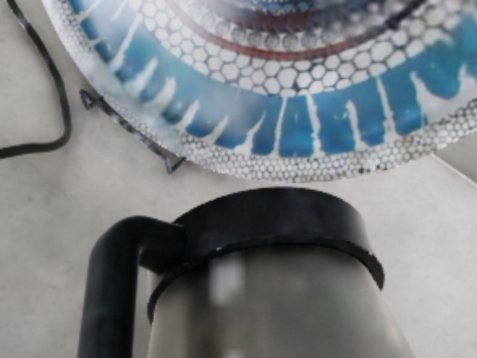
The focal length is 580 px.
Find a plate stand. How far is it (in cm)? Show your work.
Pixel: (138, 136)
Edge pixels: (79, 93), (179, 167)
Apparent span = sqrt((179 - 79)^2 + (167 - 93)^2) = 124 px
Physical span ≈ 9.4 cm
Distance = focal length * physical span / apparent span = 580 * 9.4 / 124 = 44.0 cm
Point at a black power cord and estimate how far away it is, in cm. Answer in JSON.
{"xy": [26, 149], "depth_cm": 37.5}
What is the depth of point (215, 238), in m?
0.281
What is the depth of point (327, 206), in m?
0.294
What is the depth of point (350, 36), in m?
0.392
